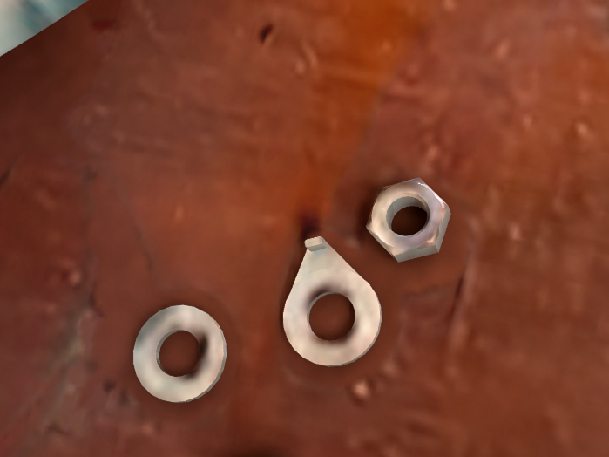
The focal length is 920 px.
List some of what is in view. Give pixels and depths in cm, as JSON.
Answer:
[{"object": "hex nut", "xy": [382, 204], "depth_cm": 15.3}, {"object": "plain washer", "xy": [172, 388], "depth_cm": 15.8}, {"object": "tab washer", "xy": [310, 277], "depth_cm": 15.8}]

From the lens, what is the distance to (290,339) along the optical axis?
15.5 centimetres

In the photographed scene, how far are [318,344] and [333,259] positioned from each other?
1.5cm

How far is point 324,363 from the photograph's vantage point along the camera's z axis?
0.153 meters

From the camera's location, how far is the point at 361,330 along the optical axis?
0.153 m

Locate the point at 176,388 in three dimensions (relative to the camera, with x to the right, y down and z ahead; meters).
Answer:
(-0.022, 0.028, 0.158)

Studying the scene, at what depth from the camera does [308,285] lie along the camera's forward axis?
157 millimetres

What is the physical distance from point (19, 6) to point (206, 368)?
6.9cm

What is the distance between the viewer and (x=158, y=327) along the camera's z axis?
16.2 centimetres

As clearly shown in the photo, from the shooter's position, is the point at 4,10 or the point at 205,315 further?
the point at 205,315

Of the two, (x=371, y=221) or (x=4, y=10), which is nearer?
(x=4, y=10)

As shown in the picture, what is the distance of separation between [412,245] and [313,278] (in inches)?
0.73

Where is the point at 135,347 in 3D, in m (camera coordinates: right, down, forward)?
(-0.030, 0.021, 0.162)

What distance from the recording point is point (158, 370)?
160 millimetres

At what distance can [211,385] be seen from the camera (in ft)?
0.516

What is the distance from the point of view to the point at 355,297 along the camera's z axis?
0.155 metres
